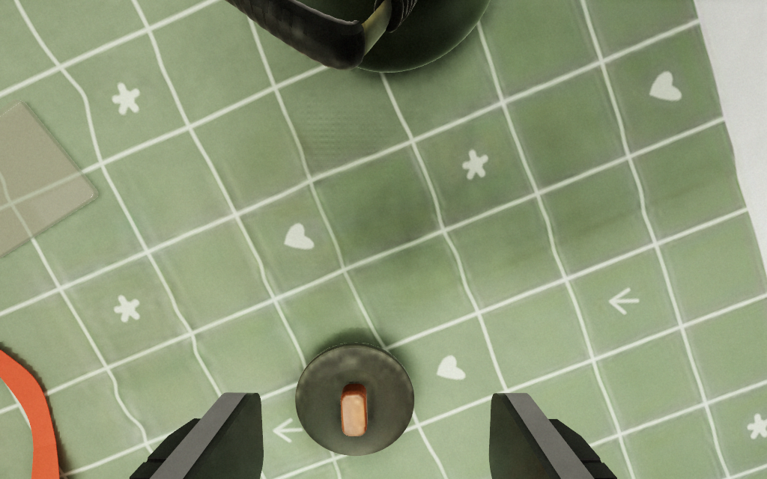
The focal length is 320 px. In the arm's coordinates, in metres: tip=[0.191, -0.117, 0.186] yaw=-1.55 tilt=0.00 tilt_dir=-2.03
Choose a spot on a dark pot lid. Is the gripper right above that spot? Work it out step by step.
Dark pot lid: pixel (353, 410)
Spot straight below the gripper: (379, 301)
Gap right in the picture ≈ -0.011 m
Gap up in the picture ≈ -0.044 m
Picture right, in the arm's axes = (cos(yaw), sin(yaw)) = (cos(-1.55), sin(-1.55)) = (0.021, -1.000)
Picture up, in the arm's axes = (-sin(yaw), cos(yaw)) = (1.000, 0.021)
Move = gap right × picture right + gap up × picture up = -0.011 × (0.021, -1.000) + (-0.044) × (1.000, 0.021) = (-0.044, 0.010) m
Goal = tip + move = (0.191, -0.117) + (-0.044, 0.010) = (0.147, -0.107) m
Distance to move = √((-0.044)² + 0.010²) = 0.045 m
Lined up (within 0.02 m)? 0.045 ≥ 0.02, so no
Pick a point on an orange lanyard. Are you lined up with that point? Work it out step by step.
Orange lanyard: pixel (46, 454)
Spot straight below the gripper: (379, 301)
Gap right in the picture ≈ -0.177 m
Gap up in the picture ≈ -0.082 m
Picture right, in the arm's axes = (cos(yaw), sin(yaw)) = (cos(-1.55), sin(-1.55)) = (0.021, -1.000)
Picture up, in the arm's axes = (-sin(yaw), cos(yaw)) = (1.000, 0.021)
Move = gap right × picture right + gap up × picture up = -0.177 × (0.021, -1.000) + (-0.082) × (1.000, 0.021) = (-0.086, 0.175) m
Goal = tip + move = (0.191, -0.117) + (-0.086, 0.175) = (0.105, 0.058) m
Distance to move = √((-0.086)² + 0.175²) = 0.195 m
Lined up (within 0.02 m)? 0.195 ≥ 0.02, so no
